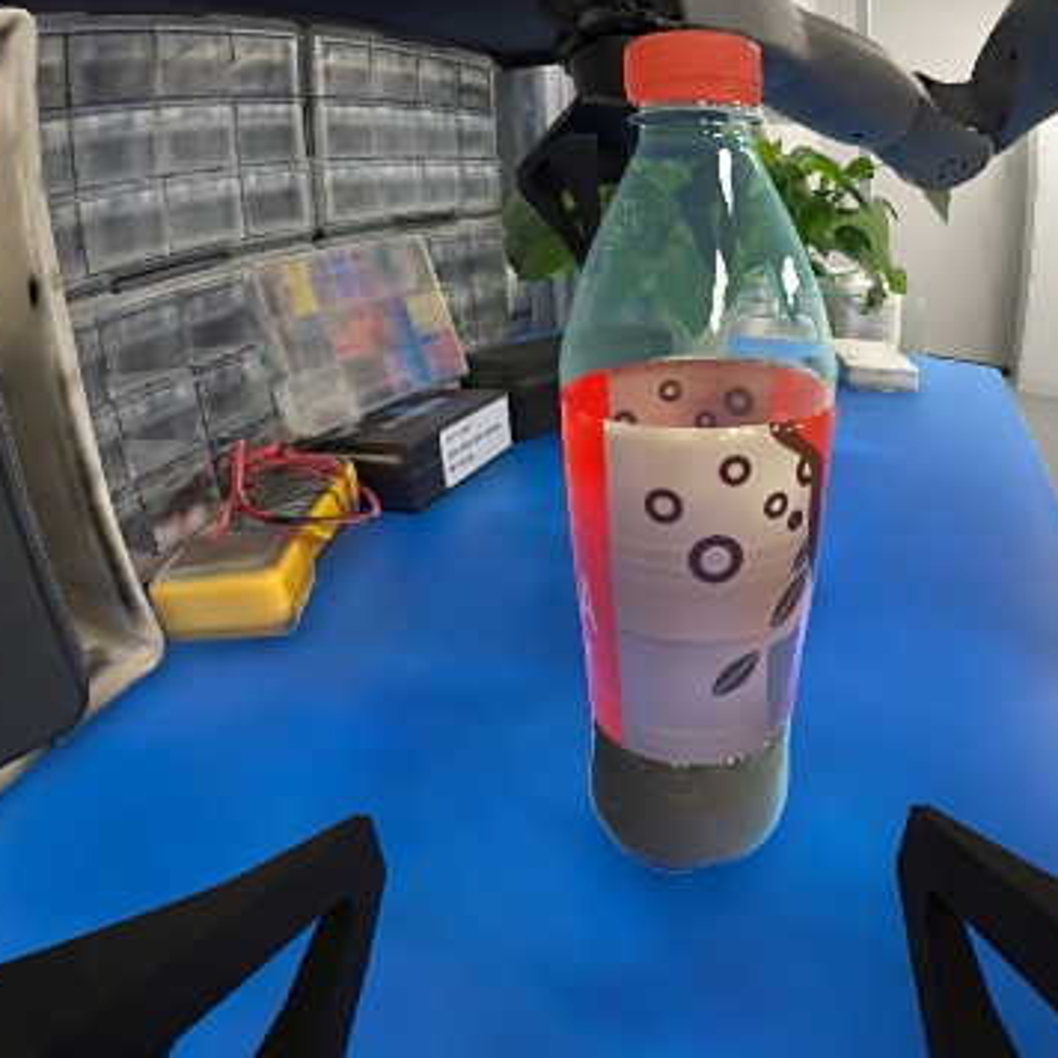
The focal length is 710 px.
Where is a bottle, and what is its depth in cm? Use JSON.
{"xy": [670, 482], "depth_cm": 14.0}
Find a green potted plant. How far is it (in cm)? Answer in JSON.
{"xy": [827, 221], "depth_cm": 65.5}
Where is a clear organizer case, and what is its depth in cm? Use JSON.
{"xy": [340, 340], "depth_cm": 45.4}
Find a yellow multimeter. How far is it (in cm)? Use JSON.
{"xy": [257, 572], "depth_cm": 31.7}
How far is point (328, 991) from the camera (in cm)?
9.1
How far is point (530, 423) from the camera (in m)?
0.581
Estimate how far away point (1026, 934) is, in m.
0.065
